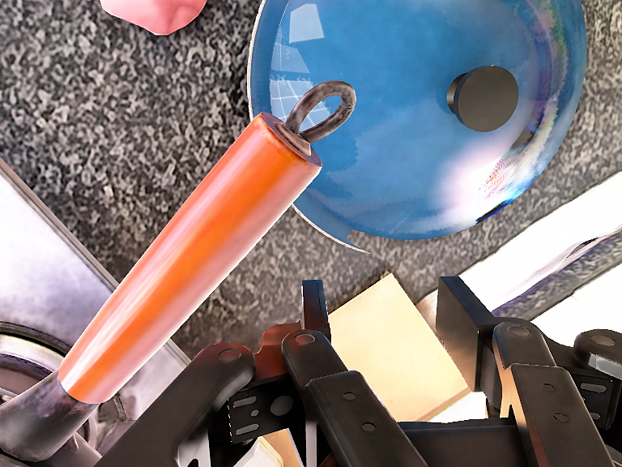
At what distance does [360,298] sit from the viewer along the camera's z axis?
0.481 m

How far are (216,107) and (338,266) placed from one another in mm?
189

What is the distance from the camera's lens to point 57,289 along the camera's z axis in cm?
36.2

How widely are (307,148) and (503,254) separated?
372mm

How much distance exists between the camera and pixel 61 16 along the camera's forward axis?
38.8cm

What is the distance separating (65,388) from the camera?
216 millimetres

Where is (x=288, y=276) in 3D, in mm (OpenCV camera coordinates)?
(-22, 42, 482)

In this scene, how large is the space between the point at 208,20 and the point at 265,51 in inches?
2.07

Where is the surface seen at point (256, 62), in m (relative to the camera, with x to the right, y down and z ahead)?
(-0.045, -0.142, 0.404)

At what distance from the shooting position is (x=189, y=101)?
41.9 cm

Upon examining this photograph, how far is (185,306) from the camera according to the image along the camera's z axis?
19.8 centimetres

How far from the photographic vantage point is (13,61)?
39.4 centimetres

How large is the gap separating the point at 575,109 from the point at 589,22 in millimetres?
75

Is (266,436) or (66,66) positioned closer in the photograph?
(66,66)

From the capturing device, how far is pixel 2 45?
1.279 feet

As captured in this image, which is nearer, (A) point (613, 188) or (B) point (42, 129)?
(B) point (42, 129)

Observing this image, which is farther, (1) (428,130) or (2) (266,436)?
(2) (266,436)
